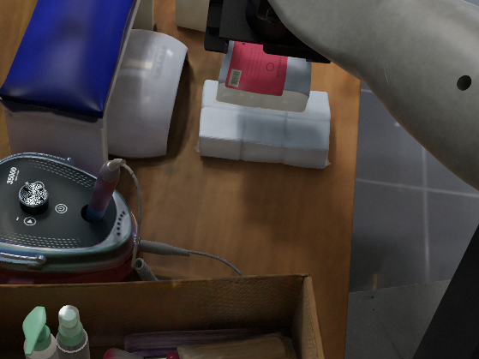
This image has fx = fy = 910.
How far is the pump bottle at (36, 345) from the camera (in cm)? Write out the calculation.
Actual size: about 2.8 cm
Endpoints: (23, 348), (56, 343)
Size in the image = sqrt((56 - 23)^2 + (348 - 343)^2) = 33 px
Distance = focal length * actual size / size in the image = 910 * 2.8 / 33 = 77.2 cm
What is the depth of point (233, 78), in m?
0.951
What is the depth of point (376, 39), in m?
0.645
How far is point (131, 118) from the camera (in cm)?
102.9
